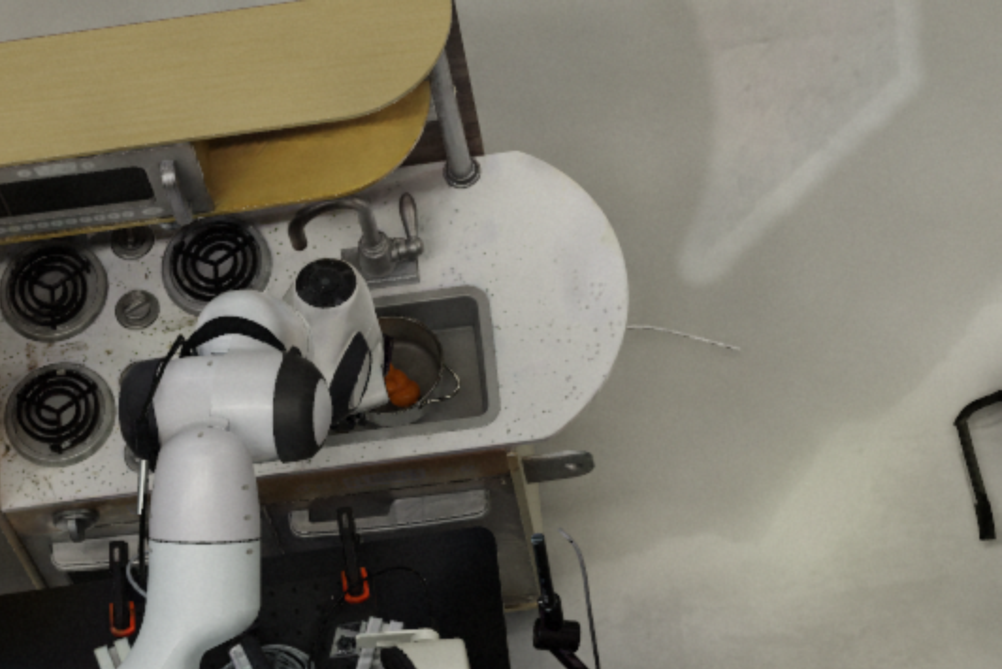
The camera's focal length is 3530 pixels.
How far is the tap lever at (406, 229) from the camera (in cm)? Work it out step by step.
True size ≈ 7.3 cm
Opposite edges: (400, 198), (412, 255)
Apparent size = √((412 − 400)² + (255 − 198)²) = 58 px
Depth = focal length × true size ÷ apparent size = 3530 × 7.3 ÷ 58 = 444.3 cm
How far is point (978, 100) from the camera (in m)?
4.892
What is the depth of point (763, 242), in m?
4.846
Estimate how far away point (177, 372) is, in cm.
352.3
